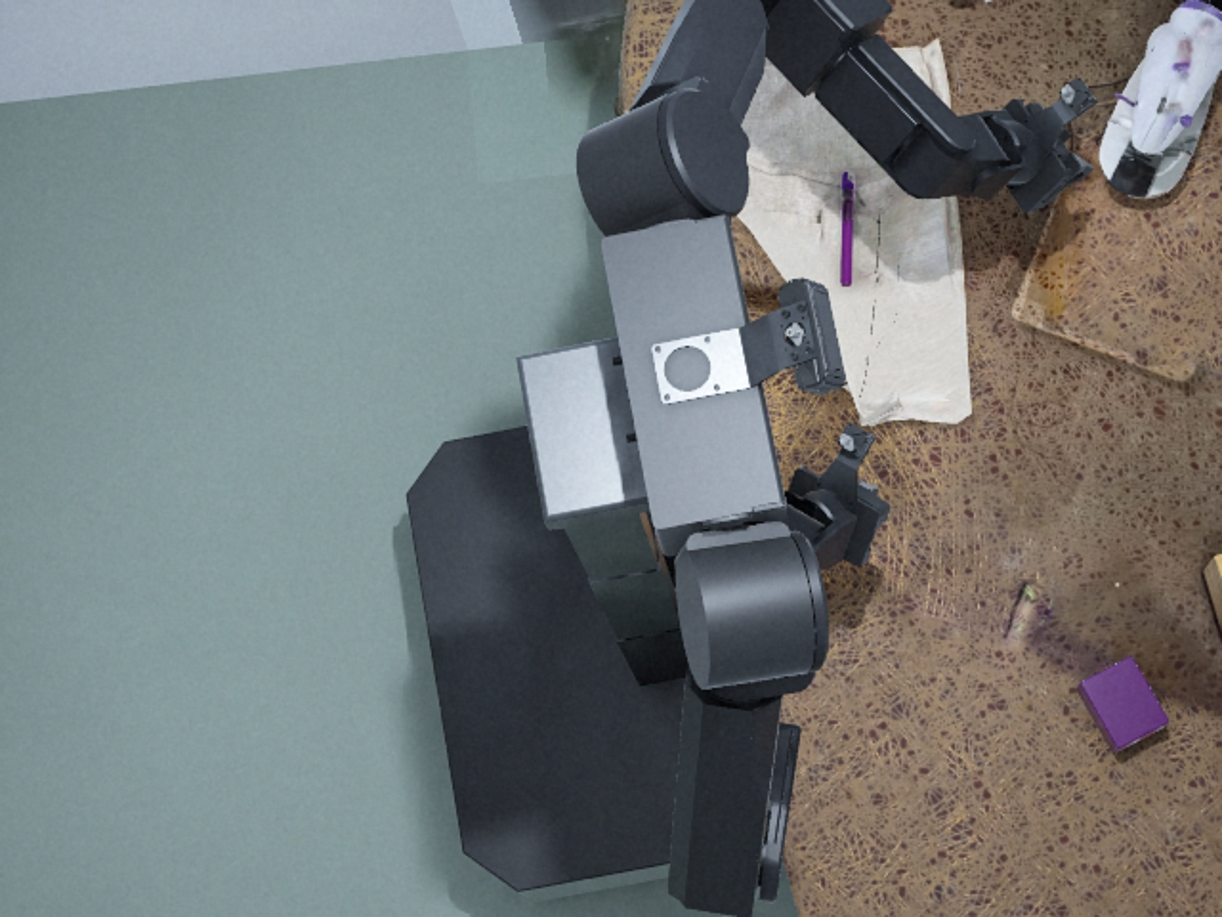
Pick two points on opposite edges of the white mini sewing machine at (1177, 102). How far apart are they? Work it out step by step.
True span ≈ 9.2 cm
Opposite edges: (1126, 85), (1206, 112)
Apparent span = √((1206 − 1126)² + (112 − 85)²) = 84 px
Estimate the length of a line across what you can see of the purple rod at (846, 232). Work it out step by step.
True span ≈ 13.4 cm
Opposite edges: (845, 286), (848, 172)
Apparent span = √((848 − 845)² + (286 − 172)²) = 114 px
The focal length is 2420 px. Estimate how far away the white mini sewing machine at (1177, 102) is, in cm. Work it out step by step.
Depth = focal length × true span / apparent span = 2420 × 9.2 / 84 = 265.0 cm
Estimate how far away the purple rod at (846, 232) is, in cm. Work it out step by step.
Depth = focal length × true span / apparent span = 2420 × 13.4 / 114 = 284.5 cm
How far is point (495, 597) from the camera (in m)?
3.19
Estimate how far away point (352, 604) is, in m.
3.45
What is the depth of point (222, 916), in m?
3.36
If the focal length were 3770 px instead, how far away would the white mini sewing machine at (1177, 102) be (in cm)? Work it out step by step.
Depth = focal length × true span / apparent span = 3770 × 9.2 / 84 = 412.9 cm
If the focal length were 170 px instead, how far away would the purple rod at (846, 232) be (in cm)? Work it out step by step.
Depth = focal length × true span / apparent span = 170 × 13.4 / 114 = 20.0 cm
